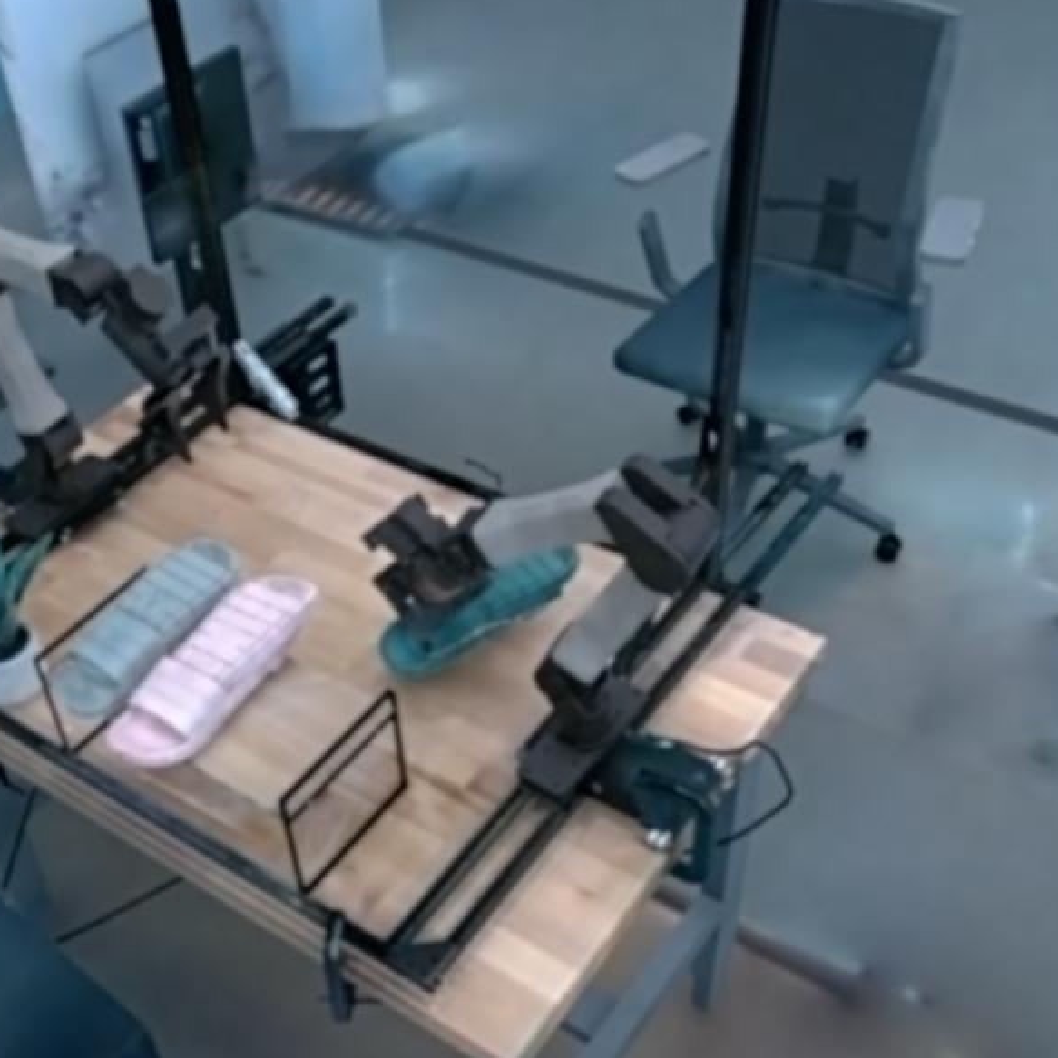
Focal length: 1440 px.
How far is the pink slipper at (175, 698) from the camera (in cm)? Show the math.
True size ~ 10.3 cm
Edges: (148, 675), (215, 732)
Size in the image = sqrt((215 - 148)**2 + (732 - 675)**2) = 88 px
Depth = focal length * true size / size in the image = 1440 * 10.3 / 88 = 168.5 cm
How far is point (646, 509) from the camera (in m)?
1.453
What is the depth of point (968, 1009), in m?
2.414
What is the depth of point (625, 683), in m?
1.816
